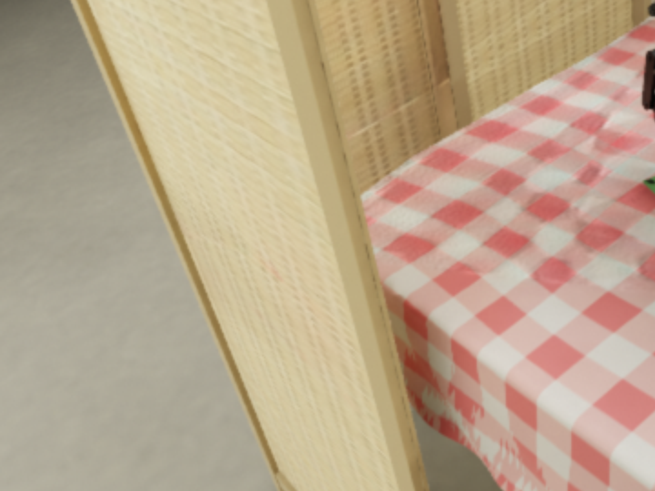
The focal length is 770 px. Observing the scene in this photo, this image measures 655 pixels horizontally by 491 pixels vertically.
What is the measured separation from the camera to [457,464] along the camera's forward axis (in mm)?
1350

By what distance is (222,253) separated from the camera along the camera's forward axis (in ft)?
2.91

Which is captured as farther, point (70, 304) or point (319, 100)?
point (70, 304)

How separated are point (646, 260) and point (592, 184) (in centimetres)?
11.1

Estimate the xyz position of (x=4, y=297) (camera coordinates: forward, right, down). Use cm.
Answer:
(203.1, -84.0, 13.3)

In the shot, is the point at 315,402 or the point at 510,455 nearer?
the point at 510,455

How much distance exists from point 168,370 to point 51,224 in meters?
0.80

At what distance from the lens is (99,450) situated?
156.2 cm

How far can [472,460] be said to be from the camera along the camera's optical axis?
1349mm

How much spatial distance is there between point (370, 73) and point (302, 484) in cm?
63.2

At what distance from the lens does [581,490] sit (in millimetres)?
553

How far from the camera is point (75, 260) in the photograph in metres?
2.08

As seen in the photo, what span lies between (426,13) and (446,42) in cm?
6.8

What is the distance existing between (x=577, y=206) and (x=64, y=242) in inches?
69.36

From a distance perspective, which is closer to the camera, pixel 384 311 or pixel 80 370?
pixel 384 311

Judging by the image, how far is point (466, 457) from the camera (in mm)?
1357

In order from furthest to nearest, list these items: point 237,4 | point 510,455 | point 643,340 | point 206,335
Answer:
point 206,335, point 510,455, point 643,340, point 237,4

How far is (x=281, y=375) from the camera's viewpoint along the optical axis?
3.136 feet

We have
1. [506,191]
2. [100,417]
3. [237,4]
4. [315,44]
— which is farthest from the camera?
[100,417]

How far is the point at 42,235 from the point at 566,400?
195.2 centimetres

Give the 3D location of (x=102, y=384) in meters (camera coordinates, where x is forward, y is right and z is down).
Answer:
(1.700, -0.486, 0.299)

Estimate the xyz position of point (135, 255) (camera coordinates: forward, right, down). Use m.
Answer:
(2.039, -0.504, 0.024)

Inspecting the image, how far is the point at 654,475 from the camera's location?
1.579ft
